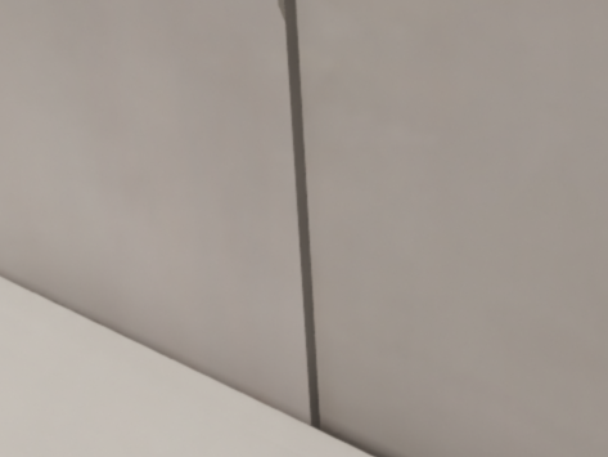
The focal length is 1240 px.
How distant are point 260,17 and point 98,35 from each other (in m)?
0.078

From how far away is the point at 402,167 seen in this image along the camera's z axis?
1.257ft

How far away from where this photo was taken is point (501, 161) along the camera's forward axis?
35.8 cm

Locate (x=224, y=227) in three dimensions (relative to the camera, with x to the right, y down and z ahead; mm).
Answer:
(-29, 0, 449)

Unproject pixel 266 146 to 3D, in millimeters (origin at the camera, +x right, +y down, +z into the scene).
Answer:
(-12, -27, 411)

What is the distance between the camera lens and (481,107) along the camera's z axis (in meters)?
0.352

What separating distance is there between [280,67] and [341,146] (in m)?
0.031

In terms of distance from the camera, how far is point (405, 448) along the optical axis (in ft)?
1.511

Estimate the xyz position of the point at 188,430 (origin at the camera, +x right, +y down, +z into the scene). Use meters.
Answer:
(-0.046, 0.079, 0.485)

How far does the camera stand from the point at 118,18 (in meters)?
0.422

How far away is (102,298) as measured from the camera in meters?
0.528

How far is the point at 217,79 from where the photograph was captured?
40.8 cm

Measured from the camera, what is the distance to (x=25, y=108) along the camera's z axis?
485 millimetres

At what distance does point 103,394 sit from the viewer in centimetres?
50.3
